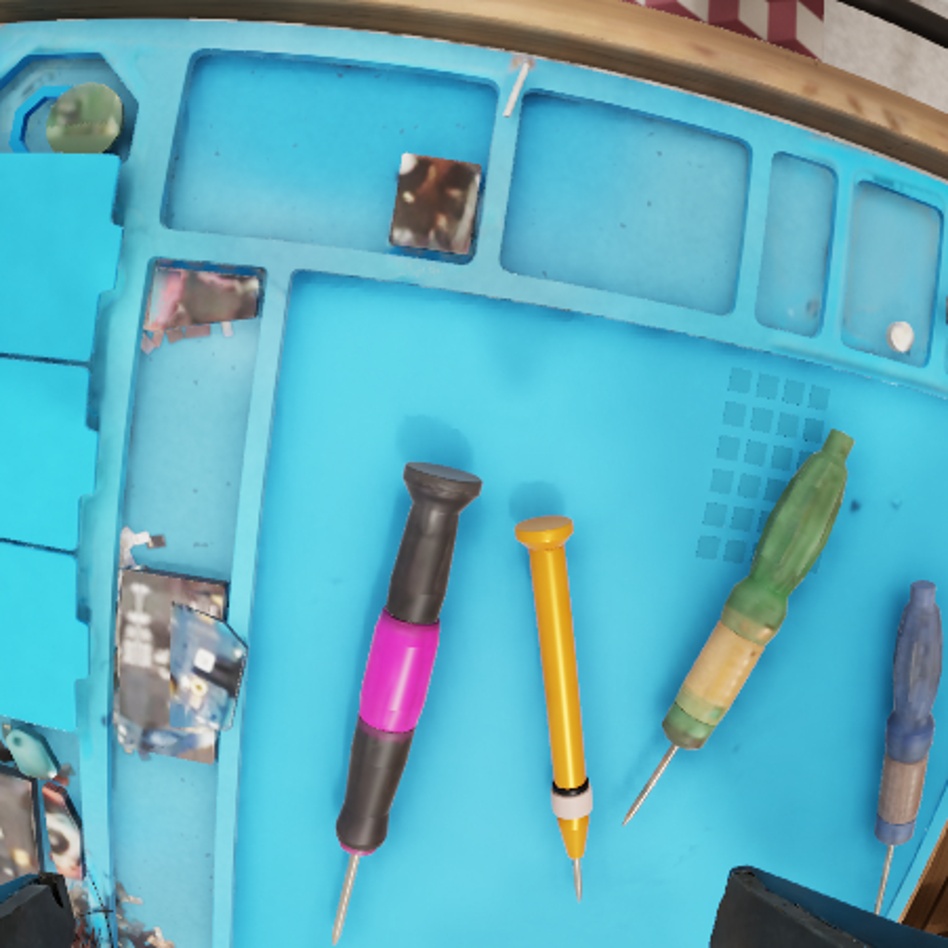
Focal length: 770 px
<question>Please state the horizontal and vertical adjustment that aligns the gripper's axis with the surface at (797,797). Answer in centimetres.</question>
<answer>Right: 11.6 cm / down: 5.6 cm.</answer>
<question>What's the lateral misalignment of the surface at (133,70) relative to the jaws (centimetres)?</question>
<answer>Left: 6.0 cm.</answer>
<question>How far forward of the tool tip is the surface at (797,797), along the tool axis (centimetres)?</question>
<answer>Approximately 9.5 cm.</answer>
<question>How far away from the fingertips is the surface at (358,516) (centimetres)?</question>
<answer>Approximately 10.4 cm.</answer>
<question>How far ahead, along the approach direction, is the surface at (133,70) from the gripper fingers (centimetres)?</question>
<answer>Approximately 10.0 cm.</answer>
